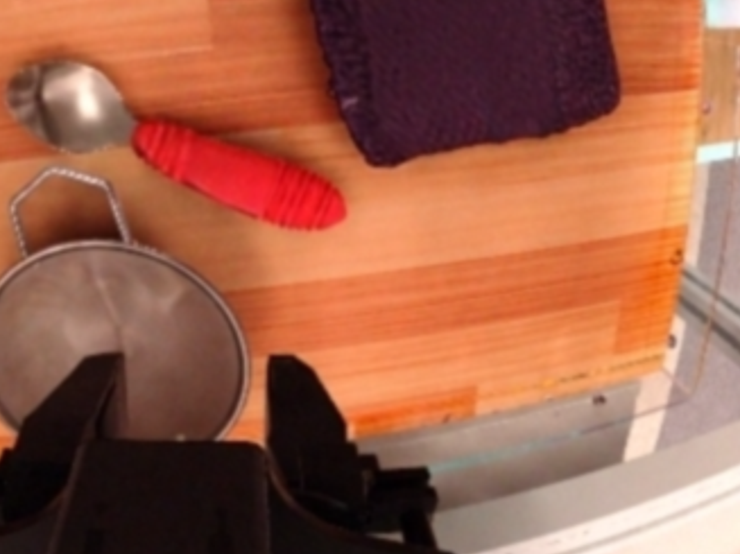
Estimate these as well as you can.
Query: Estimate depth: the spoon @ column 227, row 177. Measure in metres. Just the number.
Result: 0.208
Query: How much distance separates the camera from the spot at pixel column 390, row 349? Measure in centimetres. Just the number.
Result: 27.0
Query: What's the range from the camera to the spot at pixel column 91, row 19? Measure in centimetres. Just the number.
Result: 19.0
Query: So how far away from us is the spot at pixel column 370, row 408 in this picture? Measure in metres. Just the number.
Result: 0.281
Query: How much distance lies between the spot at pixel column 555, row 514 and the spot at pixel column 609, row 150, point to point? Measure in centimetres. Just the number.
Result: 22.5
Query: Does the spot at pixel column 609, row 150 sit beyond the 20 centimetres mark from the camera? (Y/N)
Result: Y
